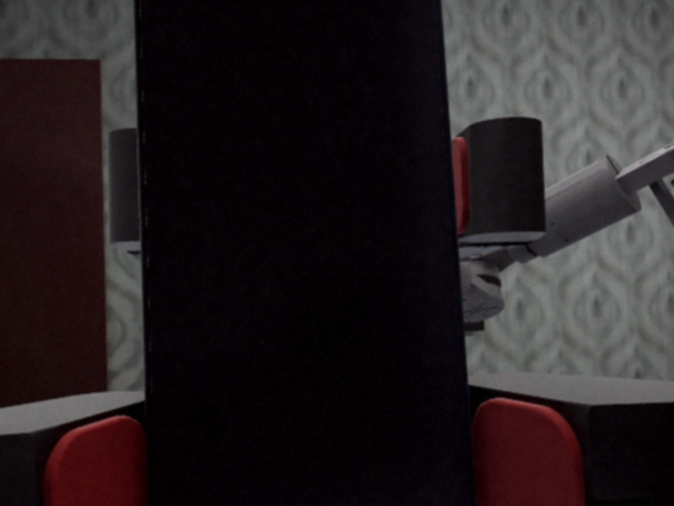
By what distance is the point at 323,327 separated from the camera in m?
0.15

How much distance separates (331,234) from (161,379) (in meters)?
0.05

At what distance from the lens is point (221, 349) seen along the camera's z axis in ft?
0.48

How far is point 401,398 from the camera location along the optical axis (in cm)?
14.7

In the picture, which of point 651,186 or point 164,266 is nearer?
point 164,266

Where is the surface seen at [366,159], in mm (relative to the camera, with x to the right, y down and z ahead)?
(7, -21, 152)

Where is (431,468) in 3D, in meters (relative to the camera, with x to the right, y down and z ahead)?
(0.021, 0.047, 0.146)

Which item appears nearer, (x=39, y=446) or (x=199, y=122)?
(x=39, y=446)

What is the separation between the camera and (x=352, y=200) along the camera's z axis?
0.496 ft

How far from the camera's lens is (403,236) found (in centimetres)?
15.1

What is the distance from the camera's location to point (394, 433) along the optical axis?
5.78 inches

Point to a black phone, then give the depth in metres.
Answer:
(279, 91), 0.153 metres

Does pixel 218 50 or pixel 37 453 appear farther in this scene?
pixel 218 50

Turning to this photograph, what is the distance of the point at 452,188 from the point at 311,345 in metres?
0.05

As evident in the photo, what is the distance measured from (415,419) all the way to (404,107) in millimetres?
71

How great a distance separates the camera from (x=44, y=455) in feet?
0.41

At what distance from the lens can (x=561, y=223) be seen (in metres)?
0.78
